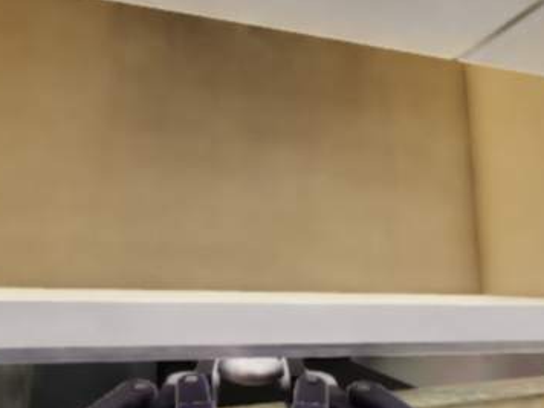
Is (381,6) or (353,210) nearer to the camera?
(381,6)

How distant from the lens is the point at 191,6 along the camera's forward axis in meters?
0.121

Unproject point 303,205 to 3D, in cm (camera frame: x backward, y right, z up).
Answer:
(-26.1, 1.9, -0.1)

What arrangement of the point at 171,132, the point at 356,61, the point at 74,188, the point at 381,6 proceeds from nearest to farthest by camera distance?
the point at 381,6, the point at 74,188, the point at 171,132, the point at 356,61

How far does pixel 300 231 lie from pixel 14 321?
6.84 inches

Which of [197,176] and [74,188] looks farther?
[197,176]

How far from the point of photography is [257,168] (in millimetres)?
257

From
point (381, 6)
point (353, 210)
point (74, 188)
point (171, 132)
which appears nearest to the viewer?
point (381, 6)

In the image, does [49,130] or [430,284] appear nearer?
[49,130]

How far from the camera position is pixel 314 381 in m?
0.157

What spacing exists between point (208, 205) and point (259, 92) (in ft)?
0.263

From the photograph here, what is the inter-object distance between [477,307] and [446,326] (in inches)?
0.55

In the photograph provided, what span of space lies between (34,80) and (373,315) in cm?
21.6

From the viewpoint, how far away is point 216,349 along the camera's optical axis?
122mm

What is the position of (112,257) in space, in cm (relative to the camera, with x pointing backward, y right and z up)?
(-22.3, -8.8, -2.9)

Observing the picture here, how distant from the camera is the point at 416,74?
0.997ft

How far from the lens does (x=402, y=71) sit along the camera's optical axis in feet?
0.987

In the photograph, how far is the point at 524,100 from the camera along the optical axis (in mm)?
267

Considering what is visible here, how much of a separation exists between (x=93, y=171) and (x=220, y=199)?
7.3 cm

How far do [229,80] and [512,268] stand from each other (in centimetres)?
21.0

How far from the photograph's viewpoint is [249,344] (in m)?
0.124

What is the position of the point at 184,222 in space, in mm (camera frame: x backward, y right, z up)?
(-238, -51, -11)

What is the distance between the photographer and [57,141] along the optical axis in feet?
0.738
